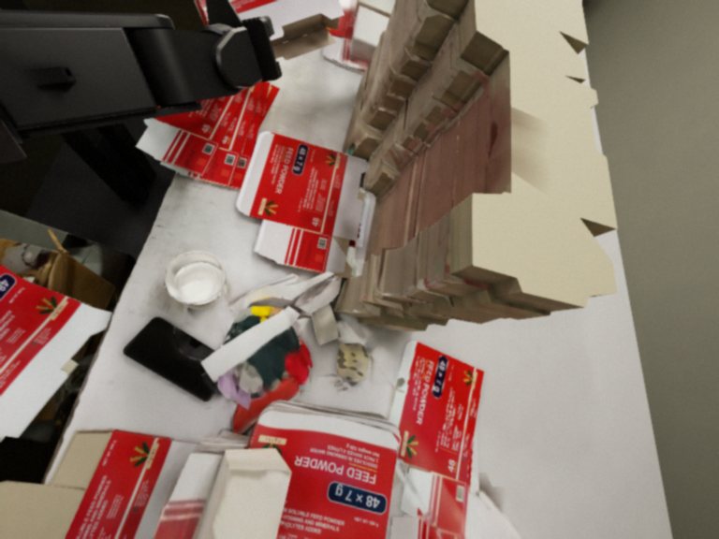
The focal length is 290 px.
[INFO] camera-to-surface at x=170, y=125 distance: 634 mm
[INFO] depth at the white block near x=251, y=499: 347 mm
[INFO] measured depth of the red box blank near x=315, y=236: 642 mm
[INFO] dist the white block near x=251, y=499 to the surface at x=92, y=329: 423 mm
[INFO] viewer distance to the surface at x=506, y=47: 384 mm
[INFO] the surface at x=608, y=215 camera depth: 344 mm
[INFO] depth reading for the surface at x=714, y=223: 1334 mm
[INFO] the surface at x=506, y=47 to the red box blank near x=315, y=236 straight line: 444 mm
